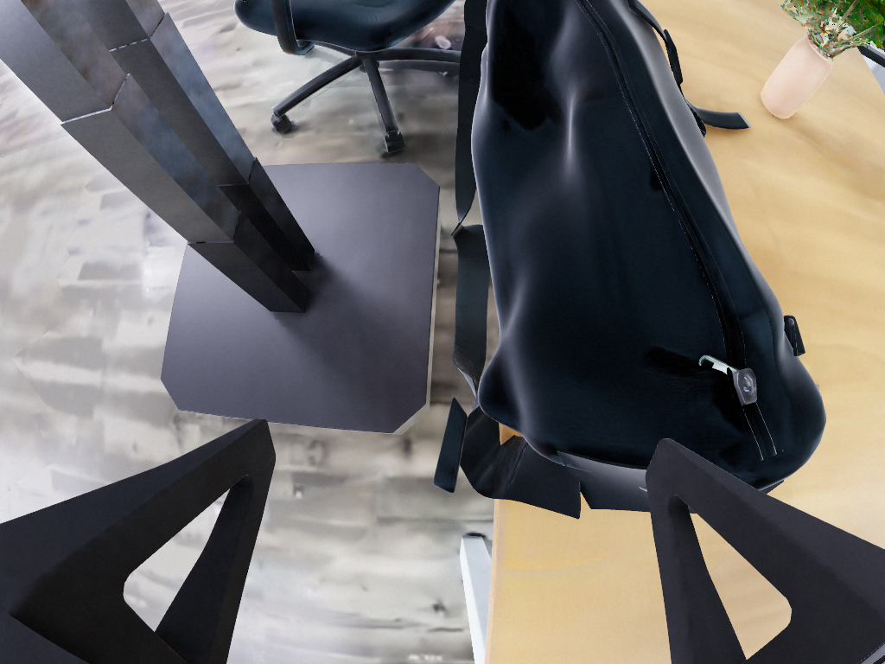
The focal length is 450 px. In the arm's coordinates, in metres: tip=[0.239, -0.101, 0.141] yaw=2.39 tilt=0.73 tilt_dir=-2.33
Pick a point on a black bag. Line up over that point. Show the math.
Black bag: pixel (610, 216)
Where the gripper would land: (451, 444)
Gap right in the picture ~ 0.081 m
Gap up in the picture ~ 0.127 m
Picture right, in the arm's axes = (cos(yaw), sin(yaw)) = (cos(2.39), sin(2.39)) = (-0.731, 0.683)
Picture up, in the arm's axes = (-sin(yaw), cos(yaw)) = (-0.683, -0.731)
Move = gap right * picture right + gap up * picture up = 0.081 * (-0.731, 0.683) + 0.127 * (-0.683, -0.731) = (-0.146, -0.038) m
New position = tip + move = (0.239, -0.101) + (-0.146, -0.038) = (0.093, -0.139) m
Distance to move = sqrt((-0.146)**2 + (-0.038)**2) = 0.151 m
Lined up to begin with (within 0.02 m)? 0.151 >= 0.02, so no
